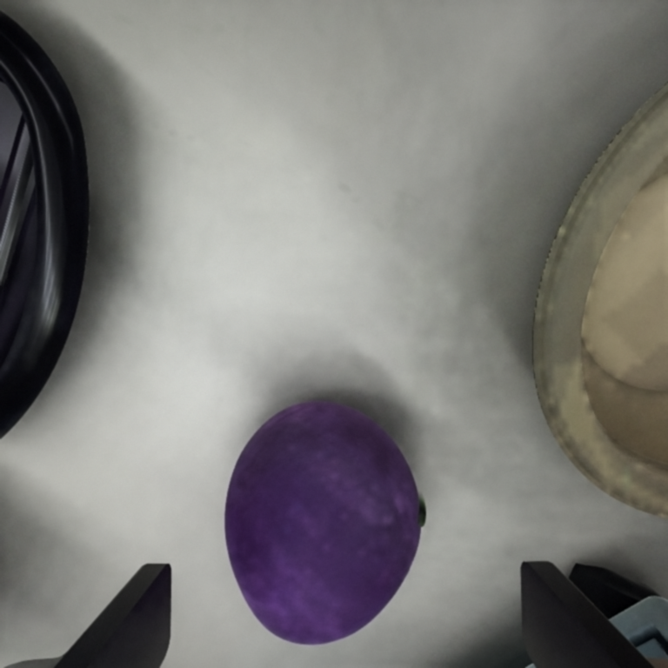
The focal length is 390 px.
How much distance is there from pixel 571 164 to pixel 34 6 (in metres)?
0.181

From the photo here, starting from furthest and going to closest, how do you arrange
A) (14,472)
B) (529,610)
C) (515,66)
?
(14,472)
(515,66)
(529,610)

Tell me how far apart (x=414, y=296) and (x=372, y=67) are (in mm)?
78

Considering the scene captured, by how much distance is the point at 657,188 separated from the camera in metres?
0.138

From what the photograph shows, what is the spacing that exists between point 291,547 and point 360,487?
0.025 metres

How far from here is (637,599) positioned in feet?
0.559

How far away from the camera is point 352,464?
0.117m

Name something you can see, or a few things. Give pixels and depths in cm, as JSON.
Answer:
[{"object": "purple egg-shaped toy", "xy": [290, 554], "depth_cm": 10.9}]

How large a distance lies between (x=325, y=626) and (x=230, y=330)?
10.3cm

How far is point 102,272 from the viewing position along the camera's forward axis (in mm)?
145

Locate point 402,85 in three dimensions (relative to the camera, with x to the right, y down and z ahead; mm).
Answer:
(22, -82, 128)

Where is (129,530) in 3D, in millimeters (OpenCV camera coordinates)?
(-95, 91, 181)

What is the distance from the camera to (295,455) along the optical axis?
0.119 meters

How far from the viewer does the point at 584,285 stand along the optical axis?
0.110 m

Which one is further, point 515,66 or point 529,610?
point 515,66

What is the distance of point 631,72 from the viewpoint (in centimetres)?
12.8

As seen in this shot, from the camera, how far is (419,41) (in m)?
0.124

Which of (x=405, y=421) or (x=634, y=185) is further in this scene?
(x=405, y=421)
